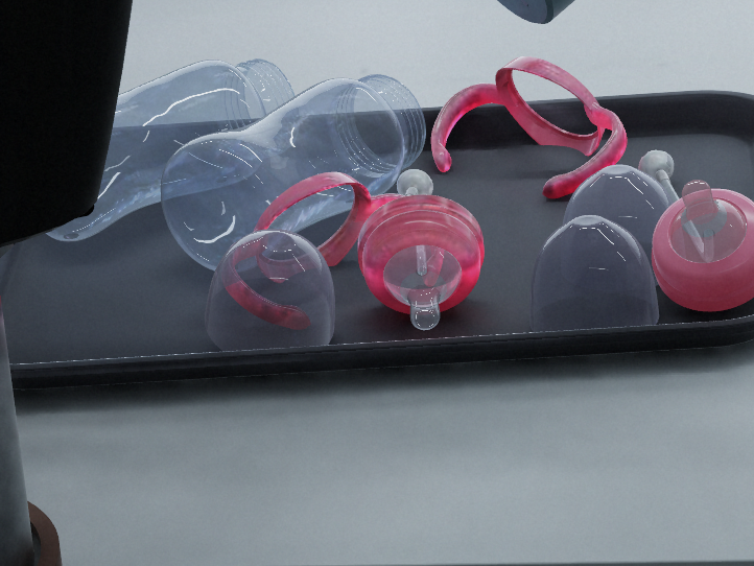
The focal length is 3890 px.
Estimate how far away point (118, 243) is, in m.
1.95
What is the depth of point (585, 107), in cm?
199.2
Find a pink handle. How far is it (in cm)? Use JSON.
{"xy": [507, 96], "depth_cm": 202.8}
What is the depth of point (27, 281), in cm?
191.4
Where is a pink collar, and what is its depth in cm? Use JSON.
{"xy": [449, 272], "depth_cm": 181.5}
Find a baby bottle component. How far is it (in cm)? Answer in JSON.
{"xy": [713, 233], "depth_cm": 180.6}
